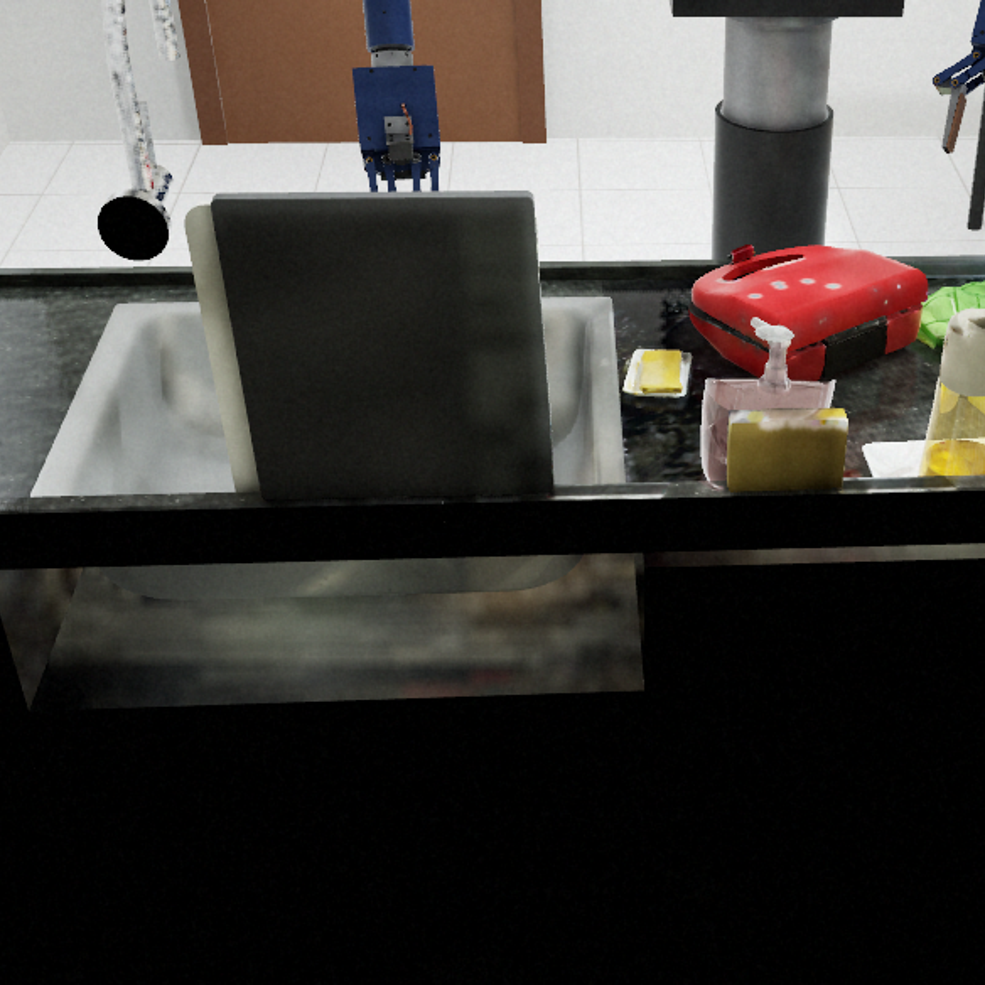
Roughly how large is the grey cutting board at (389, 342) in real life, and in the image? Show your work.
Physical size ≈ 25.6 cm
Edges: (234, 346), (544, 339)
Apparent size = √((544 − 234)² + (346 − 339)²) = 310 px
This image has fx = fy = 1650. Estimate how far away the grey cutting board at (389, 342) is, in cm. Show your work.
Depth = focal length × physical size / apparent size = 1650 × 25.6 / 310 = 136.3 cm
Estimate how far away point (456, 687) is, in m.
1.627
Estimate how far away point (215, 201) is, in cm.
129.1
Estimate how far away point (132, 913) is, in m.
1.759
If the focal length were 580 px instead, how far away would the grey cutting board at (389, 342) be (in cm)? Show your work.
Depth = focal length × physical size / apparent size = 580 × 25.6 / 310 = 47.9 cm
